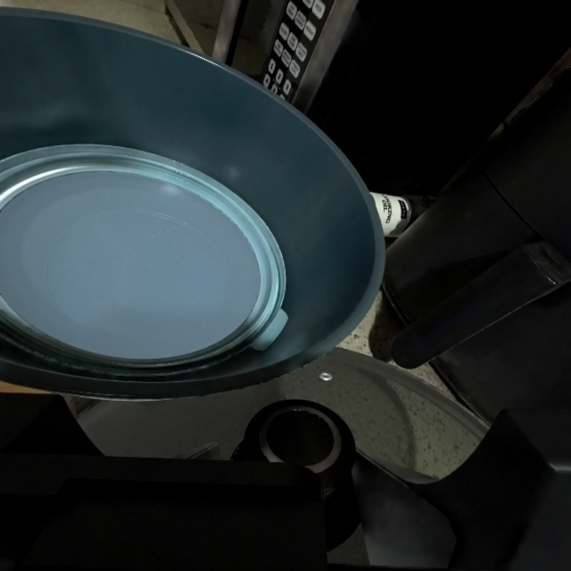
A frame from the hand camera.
Sideways and up-down adjustment to point the claw at the spot at (302,190)? 8 millimeters right; 79 millimeters up
Say how the jaws should travel, in their own frame, to arrive at the blue bowl at pixel (59,100). 180 millimeters left; 150 millimeters up; 186 millimeters forward
Looking at this photo, what's the depth of the spot at (302,190)? about 312 millimeters
Gripper aimed at the spot at (227,205), within 49 millimeters? Return a boolean. false
Measure the gap from the fingertips to the spot at (157,96). about 303 millimeters
How far ahead of the fingertips is the spot at (227,205), measured along the gripper's pointing direction? about 222 millimeters
